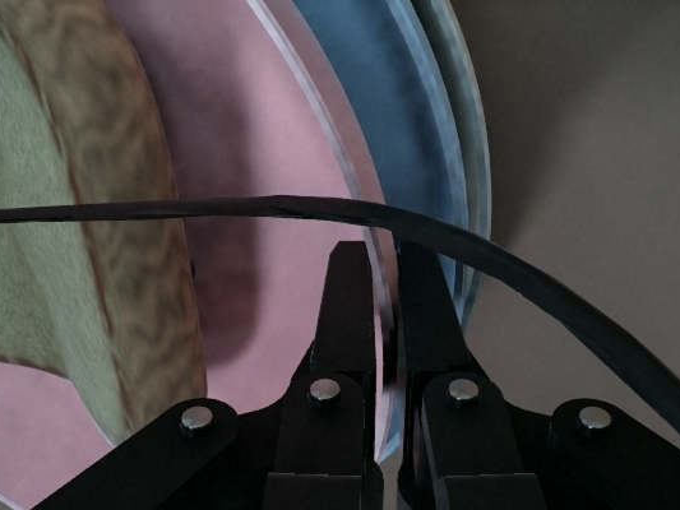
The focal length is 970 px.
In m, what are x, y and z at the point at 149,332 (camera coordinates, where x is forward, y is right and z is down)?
(0.189, -0.037, 0.015)

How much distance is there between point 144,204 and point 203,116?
0.186 ft

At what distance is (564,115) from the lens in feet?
0.712

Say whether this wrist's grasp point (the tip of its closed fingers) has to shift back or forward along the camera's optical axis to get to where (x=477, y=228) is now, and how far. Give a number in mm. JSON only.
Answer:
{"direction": "forward", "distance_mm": 26}

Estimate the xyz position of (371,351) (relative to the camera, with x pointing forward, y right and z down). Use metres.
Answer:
(0.156, 0.005, 0.015)

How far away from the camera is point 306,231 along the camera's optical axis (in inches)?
7.98

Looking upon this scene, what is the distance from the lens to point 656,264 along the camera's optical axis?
225mm

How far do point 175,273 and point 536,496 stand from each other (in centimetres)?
9.0

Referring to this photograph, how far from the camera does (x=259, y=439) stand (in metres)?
0.145

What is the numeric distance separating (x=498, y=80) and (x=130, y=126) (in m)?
0.090

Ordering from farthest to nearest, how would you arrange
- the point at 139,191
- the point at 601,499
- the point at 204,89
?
the point at 204,89, the point at 139,191, the point at 601,499

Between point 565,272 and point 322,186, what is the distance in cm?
7.5

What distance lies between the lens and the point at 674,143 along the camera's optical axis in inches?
8.22

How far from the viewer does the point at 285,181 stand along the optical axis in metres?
0.199

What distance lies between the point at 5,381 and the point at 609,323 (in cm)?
21.4

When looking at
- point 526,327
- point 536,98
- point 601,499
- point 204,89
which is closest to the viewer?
point 601,499

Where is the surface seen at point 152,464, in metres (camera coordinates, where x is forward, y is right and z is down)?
(0.134, -0.026, 0.029)

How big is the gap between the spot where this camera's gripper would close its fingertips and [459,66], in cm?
4.6

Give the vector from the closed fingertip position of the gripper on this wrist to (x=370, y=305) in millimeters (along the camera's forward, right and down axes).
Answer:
(-22, -3, 2)

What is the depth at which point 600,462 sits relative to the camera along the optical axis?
134 mm

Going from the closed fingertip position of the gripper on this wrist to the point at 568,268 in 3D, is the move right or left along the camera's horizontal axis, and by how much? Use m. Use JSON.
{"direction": "right", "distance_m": 0.047}

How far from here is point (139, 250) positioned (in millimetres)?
179

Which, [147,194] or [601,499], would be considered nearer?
[601,499]

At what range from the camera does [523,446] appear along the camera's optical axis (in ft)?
0.470

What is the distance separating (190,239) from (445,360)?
0.286 ft

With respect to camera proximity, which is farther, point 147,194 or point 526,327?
point 526,327

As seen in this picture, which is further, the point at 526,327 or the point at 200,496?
the point at 526,327
